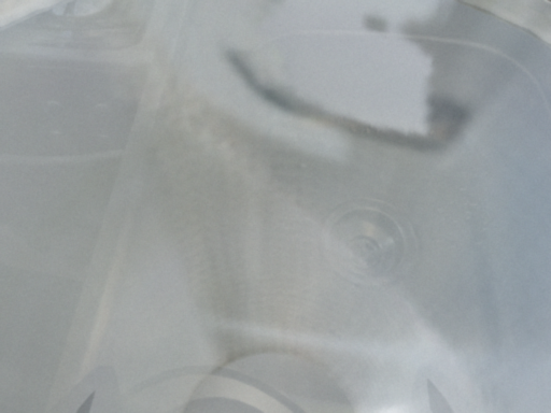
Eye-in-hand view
- What is the distance between the camera and the surface at (508, 11) in metres? Number only.
= 0.05
- How much distance separates the camera from the surface at (491, 2) in metres? Number only.
= 0.05
- Please tell me the depth of the surface at (546, 25) as seen from the camera. Answer in metres. Number only.
= 0.05
- Range to the surface at (525, 1) in metres? Number only.
= 0.05
- From this vantage point, how far off is the surface at (524, 13) in metres? Number only.
= 0.05
